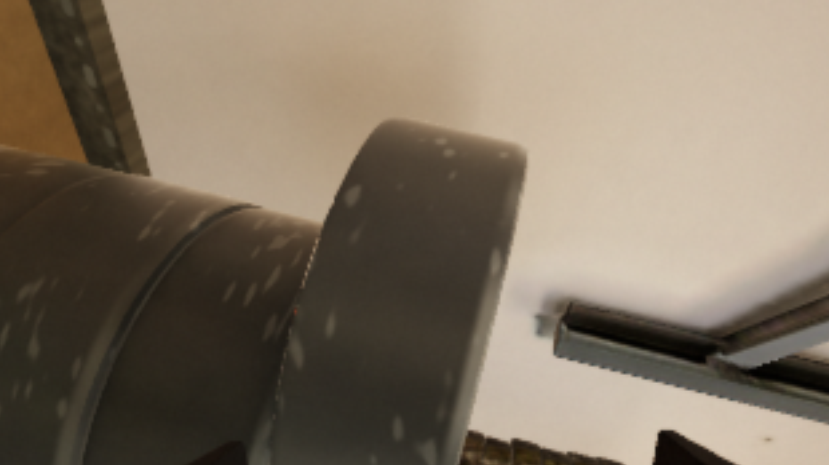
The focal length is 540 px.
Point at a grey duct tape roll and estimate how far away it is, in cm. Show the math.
Pixel: (375, 316)
Edge pixels: (297, 306), (486, 353)
Size in the image = √((486 - 297)² + (353 - 306)²) = 195 px
Real size ≈ 4.9 cm
Depth = focal length · real size / size in the image = 540 · 4.9 / 195 = 13.6 cm
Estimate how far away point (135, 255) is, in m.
0.163
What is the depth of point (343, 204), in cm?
14.3
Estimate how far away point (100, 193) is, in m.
0.182
